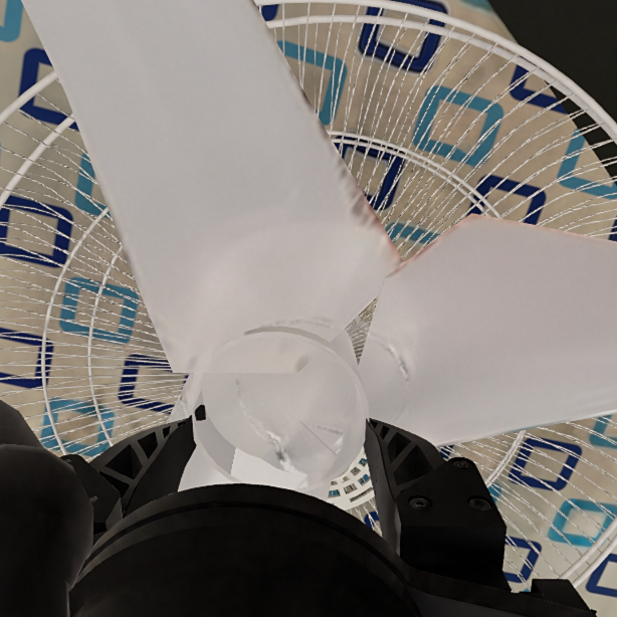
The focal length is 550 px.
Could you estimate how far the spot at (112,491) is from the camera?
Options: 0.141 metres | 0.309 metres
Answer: 0.141 metres
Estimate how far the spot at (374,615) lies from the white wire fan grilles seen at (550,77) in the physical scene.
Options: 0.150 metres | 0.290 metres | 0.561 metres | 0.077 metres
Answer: 0.290 metres
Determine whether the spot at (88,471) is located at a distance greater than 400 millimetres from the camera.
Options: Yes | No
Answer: No
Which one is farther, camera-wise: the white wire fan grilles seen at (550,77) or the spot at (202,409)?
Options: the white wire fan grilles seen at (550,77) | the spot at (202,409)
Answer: the white wire fan grilles seen at (550,77)
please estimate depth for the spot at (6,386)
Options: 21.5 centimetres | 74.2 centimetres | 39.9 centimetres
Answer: 39.9 centimetres
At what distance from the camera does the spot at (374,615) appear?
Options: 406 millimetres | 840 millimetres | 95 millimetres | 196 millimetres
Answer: 95 millimetres
